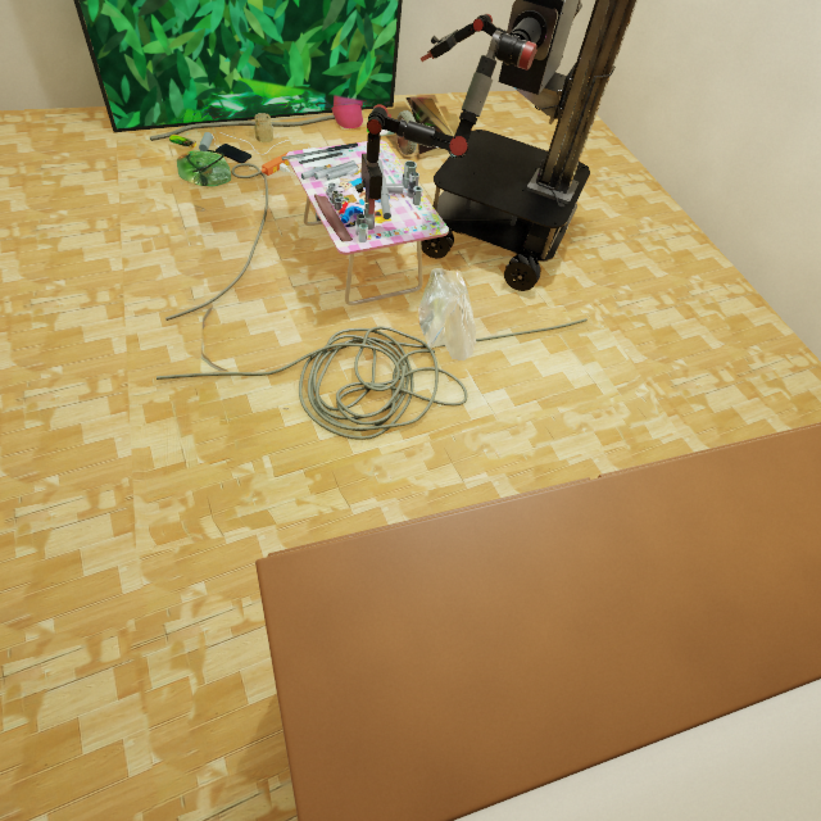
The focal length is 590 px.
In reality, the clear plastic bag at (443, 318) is 0.7 ft wide.
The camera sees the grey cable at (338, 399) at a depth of 6.8 ft.
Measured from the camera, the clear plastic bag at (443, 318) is 7.4 ft away.
